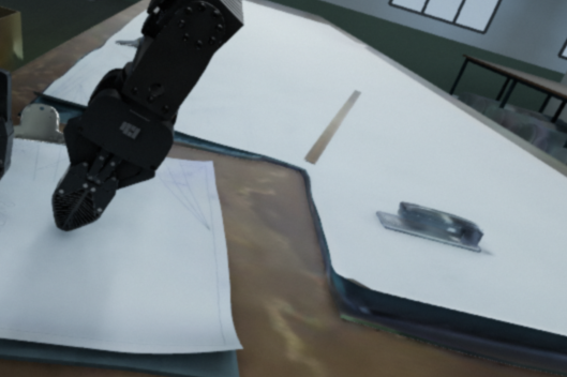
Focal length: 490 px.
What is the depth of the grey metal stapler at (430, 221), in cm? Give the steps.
Physical span ≈ 4.7 cm
Opposite edges: (426, 238), (434, 208)
Span in the image = √((434 − 426)² + (238 − 208)²) = 31 px
Distance = focal length × physical span ÷ span in the image = 490 × 4.7 ÷ 31 = 74.3 cm
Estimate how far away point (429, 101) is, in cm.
196.3
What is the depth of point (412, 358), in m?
0.47
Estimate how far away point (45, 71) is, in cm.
96.9
